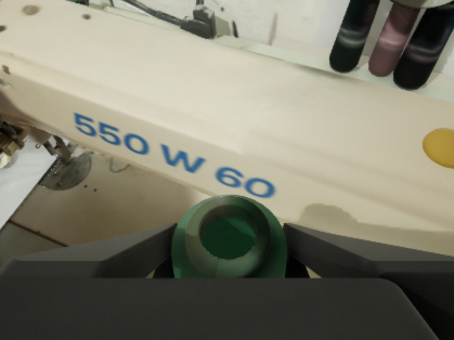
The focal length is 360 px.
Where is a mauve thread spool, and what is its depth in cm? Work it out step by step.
Location: (399, 24)
Edge pixels: (379, 34), (405, 45)
Apparent size = √((405 - 379)² + (45 - 34)²) = 28 px
True size ≈ 3.6 cm
Depth = focal length × true size / apparent size = 360 × 3.6 / 28 = 46.3 cm
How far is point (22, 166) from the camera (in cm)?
45.0
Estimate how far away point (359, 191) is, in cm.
18.9
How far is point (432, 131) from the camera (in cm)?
18.8
